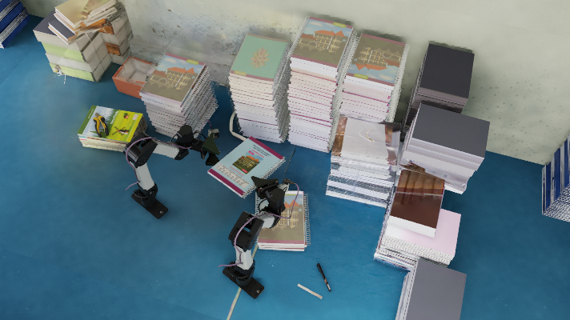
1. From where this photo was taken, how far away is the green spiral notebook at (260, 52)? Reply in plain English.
7.8 feet or so.
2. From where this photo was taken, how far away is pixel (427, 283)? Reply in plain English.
6.4 feet or so.
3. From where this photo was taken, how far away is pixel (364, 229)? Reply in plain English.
7.6 feet or so.
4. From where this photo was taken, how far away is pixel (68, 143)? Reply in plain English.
8.5 feet or so.
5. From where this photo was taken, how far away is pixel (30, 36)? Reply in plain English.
10.1 feet or so.
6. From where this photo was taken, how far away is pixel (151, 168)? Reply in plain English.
8.2 feet or so.
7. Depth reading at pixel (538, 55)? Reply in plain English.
Pixel (538, 55) sits about 7.0 feet away.
